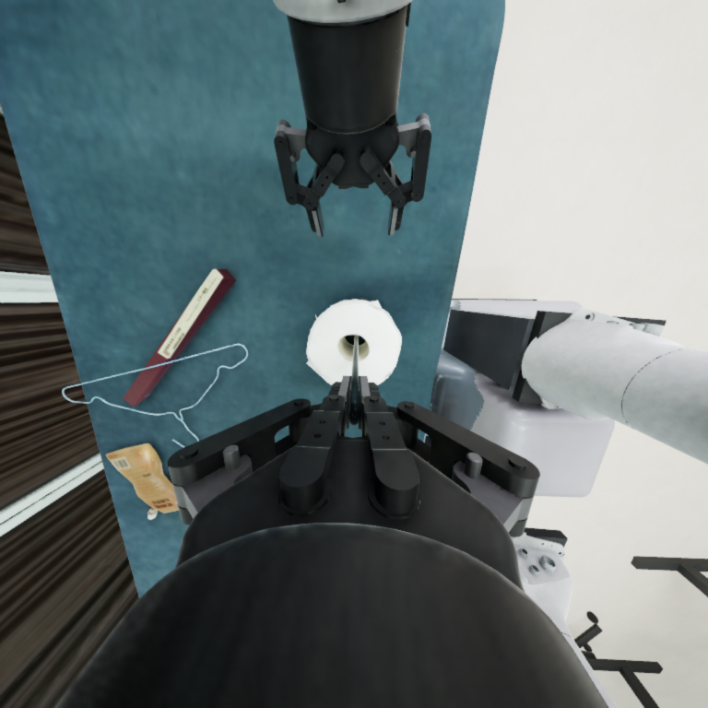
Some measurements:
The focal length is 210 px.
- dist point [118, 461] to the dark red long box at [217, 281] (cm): 47.8
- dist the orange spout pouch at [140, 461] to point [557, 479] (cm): 87.9
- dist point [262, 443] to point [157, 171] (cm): 49.3
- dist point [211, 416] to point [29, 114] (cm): 54.7
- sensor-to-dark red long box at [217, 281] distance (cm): 34.4
